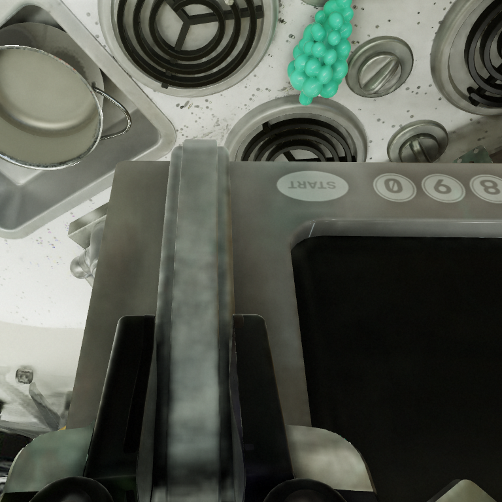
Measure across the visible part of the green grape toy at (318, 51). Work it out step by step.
Physical size ≈ 4.3 cm
Endpoints: (293, 48), (348, 55)
Size in pixels = √((348 - 293)² + (55 - 48)²) = 55 px
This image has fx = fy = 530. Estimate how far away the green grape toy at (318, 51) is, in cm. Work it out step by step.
Depth = focal length · physical size / size in pixels = 530 · 4.3 / 55 = 41.4 cm
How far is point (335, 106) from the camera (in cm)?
45.6
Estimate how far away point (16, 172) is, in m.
0.606
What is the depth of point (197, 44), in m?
0.415
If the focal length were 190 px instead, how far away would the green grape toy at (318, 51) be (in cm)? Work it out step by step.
Depth = focal length · physical size / size in pixels = 190 · 4.3 / 55 = 14.9 cm
